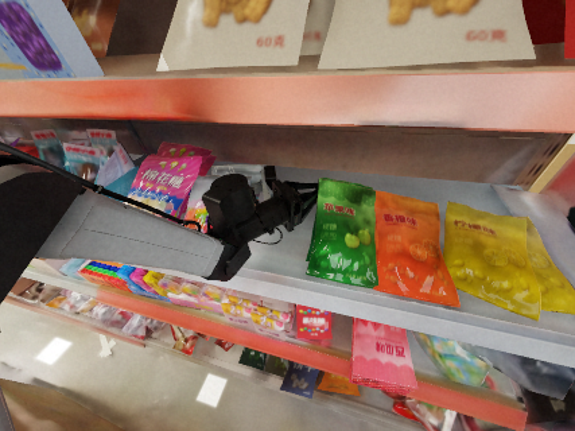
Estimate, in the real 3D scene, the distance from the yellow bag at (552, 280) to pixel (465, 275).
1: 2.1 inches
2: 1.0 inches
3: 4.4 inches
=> 3: 4.4 inches
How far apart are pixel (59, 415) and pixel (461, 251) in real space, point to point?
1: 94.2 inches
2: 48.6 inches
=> 2: 48.6 inches
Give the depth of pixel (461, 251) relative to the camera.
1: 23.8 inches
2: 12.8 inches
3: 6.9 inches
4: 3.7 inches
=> 2: 12.8 inches
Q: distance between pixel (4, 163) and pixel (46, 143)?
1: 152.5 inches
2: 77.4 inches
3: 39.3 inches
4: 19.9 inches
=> 4: 19.9 inches
